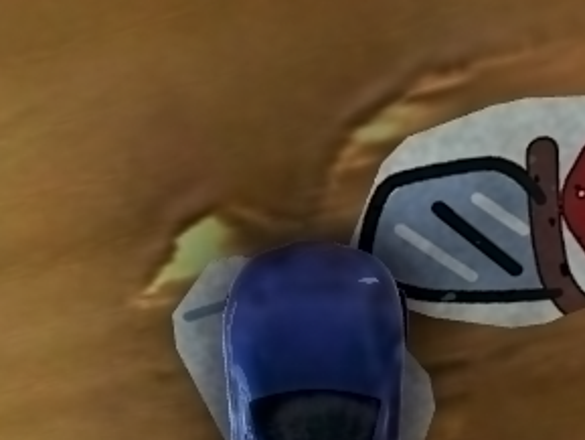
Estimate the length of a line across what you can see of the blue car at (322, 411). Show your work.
Physical size ~ 3.0 cm
Edges: (229, 411), (400, 411)
Size in the image = 400 - 229 = 171 px
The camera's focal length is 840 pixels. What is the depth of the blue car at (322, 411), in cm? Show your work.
Depth = focal length * physical size / size in the image = 840 * 3.0 / 171 = 14.7 cm
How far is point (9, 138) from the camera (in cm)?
14.1
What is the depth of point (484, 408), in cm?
16.6
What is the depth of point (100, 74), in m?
0.137
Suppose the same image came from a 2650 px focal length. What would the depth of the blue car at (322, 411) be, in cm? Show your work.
Depth = focal length * physical size / size in the image = 2650 * 3.0 / 171 = 46.5 cm
